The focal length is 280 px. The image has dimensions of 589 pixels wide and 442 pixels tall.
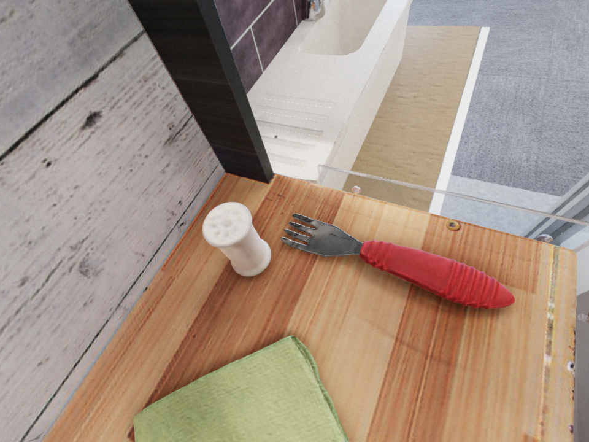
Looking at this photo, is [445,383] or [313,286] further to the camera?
[313,286]

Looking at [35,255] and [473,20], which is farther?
[473,20]

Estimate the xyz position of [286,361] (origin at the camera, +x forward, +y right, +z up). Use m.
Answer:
(0.156, -0.005, -0.079)

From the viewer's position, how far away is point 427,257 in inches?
6.66

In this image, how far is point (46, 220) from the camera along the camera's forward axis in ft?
0.433

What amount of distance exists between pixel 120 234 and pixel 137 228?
0.039 ft

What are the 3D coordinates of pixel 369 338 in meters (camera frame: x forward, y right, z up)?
(0.165, 0.043, -0.068)

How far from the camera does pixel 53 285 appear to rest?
0.144 m

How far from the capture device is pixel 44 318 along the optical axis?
0.473 ft

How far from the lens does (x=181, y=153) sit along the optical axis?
199 millimetres

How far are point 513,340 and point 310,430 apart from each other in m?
0.117

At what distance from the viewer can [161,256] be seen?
0.209 meters

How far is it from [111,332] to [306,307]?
0.137 metres

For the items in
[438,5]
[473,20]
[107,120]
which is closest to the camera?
[107,120]

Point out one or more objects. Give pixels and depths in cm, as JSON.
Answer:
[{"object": "fork", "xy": [491, 296], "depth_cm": 15.7}, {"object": "white cylinder", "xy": [241, 240], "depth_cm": 15.5}]

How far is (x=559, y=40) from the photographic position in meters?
1.092

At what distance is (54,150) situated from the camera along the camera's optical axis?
127 mm

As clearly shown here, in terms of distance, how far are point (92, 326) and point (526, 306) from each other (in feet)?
0.849
